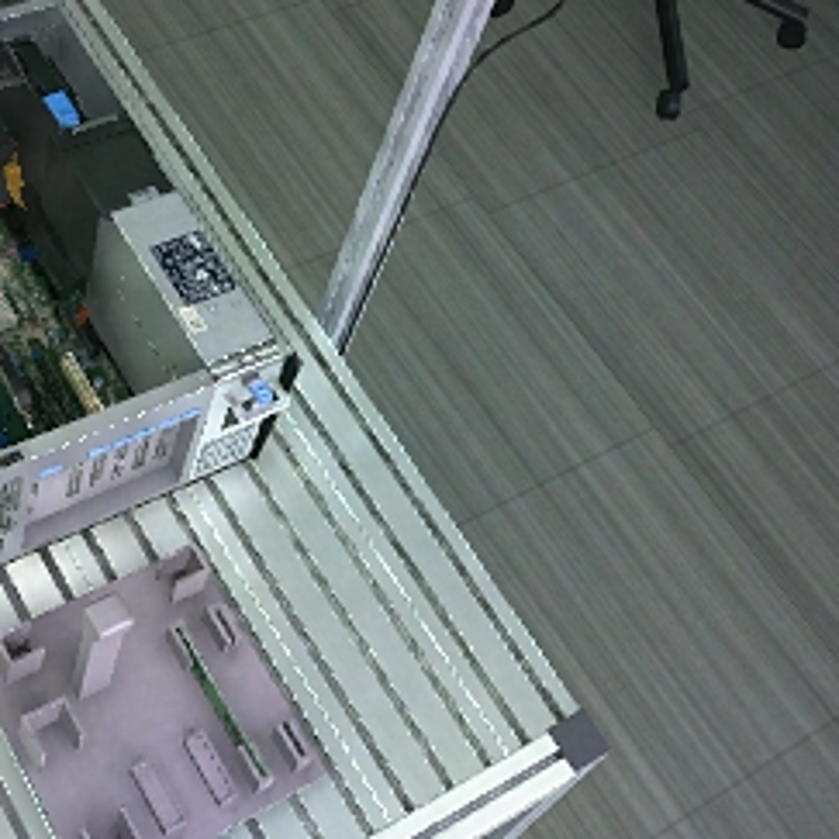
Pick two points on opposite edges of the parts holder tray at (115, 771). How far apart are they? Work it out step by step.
Physical size ≈ 20.7 cm
Edge pixels: (27, 776), (258, 655)
Size in pixels = √((258 − 27)² + (776 − 655)²) = 261 px
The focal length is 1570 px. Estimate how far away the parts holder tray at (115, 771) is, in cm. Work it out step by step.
Distance = focal length × physical size / size in pixels = 1570 × 20.7 / 261 = 124.5 cm
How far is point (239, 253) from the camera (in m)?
1.503
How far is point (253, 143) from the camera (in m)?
2.643
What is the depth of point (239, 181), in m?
2.591
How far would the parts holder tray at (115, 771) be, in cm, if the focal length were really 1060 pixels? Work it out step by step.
Distance = focal length × physical size / size in pixels = 1060 × 20.7 / 261 = 84.1 cm
